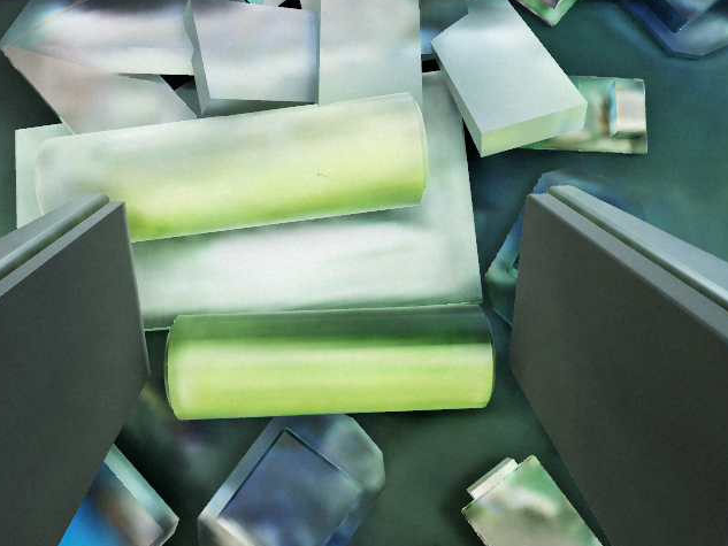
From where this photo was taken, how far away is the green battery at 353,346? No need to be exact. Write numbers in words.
nine centimetres
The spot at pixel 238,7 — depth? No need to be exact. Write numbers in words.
nine centimetres
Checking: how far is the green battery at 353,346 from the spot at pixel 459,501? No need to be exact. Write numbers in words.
three centimetres
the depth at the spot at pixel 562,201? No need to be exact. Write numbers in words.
eight centimetres
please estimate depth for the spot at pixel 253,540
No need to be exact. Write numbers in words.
nine centimetres
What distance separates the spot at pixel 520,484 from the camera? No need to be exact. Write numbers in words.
ten centimetres
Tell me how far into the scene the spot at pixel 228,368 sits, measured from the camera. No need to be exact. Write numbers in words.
nine centimetres
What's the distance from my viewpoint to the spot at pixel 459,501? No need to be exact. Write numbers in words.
ten centimetres
